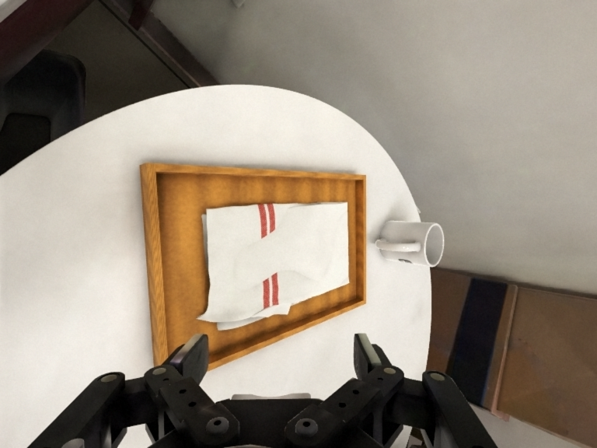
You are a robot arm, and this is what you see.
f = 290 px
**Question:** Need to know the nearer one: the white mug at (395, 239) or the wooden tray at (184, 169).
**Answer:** wooden tray

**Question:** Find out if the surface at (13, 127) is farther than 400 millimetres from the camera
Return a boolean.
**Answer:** true

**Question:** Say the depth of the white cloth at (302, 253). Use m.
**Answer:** 0.419

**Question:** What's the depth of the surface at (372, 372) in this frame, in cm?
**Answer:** 12.7

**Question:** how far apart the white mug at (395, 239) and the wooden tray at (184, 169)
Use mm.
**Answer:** 405

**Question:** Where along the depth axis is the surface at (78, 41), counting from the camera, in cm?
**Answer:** 83.9

